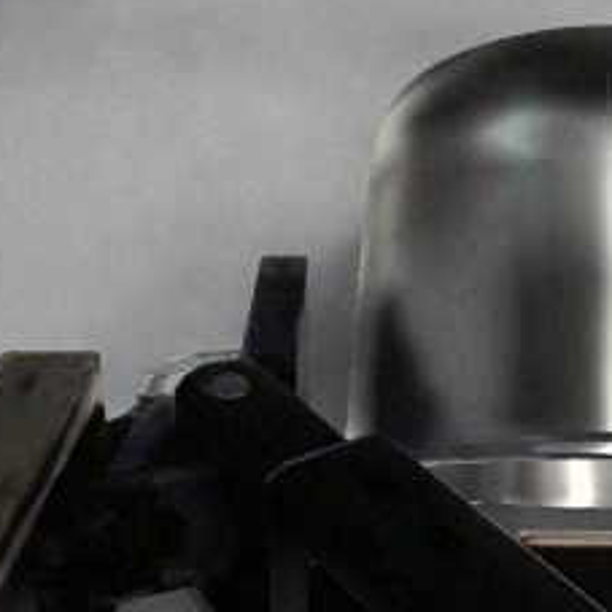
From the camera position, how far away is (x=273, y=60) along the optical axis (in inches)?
8.61

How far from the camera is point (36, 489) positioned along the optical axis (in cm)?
10.0

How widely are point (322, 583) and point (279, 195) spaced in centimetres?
11.9

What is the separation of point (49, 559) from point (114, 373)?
0.297 ft

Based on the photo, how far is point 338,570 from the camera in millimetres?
93

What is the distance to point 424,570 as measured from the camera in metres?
0.09

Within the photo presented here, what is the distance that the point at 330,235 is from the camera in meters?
0.21

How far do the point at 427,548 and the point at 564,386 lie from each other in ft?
0.14

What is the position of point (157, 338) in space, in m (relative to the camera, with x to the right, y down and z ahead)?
(-0.028, 0.006, 0.206)

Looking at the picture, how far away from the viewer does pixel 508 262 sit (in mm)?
132

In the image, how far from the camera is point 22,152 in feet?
0.73

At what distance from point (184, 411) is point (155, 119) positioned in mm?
112

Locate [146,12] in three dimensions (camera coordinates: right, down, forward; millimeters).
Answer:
(-34, -63, 225)

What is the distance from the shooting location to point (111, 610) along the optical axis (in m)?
0.12
